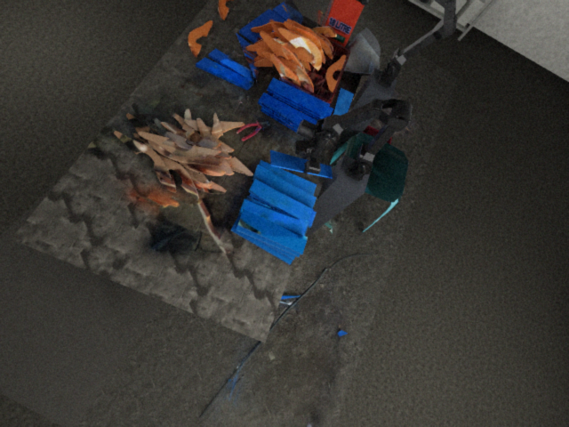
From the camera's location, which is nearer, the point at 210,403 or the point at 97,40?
the point at 210,403

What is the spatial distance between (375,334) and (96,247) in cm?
165.5

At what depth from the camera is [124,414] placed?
139.7 cm

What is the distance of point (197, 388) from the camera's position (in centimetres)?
150.9

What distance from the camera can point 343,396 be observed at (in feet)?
5.52

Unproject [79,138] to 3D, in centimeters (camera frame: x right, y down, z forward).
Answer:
(-128.0, -46.9, 178.3)

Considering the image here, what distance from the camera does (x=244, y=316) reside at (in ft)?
3.54

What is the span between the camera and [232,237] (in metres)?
1.17

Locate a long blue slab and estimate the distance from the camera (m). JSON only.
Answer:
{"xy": [294, 165], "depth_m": 1.246}

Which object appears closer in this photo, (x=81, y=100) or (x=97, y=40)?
(x=81, y=100)

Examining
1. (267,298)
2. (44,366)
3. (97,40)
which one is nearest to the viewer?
(267,298)

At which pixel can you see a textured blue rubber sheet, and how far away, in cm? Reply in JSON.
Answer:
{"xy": [320, 107], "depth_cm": 133.4}

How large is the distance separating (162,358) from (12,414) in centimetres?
64.0

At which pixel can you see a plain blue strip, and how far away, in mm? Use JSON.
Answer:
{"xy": [290, 224], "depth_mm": 1203}

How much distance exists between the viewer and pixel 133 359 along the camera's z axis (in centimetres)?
147.8

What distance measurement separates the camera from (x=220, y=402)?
1514 mm

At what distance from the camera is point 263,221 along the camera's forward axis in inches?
45.71

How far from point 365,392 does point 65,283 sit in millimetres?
1810

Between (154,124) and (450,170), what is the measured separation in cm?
241.0

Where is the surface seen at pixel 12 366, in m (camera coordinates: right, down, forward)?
(-1.286, 0.724, 1.347)
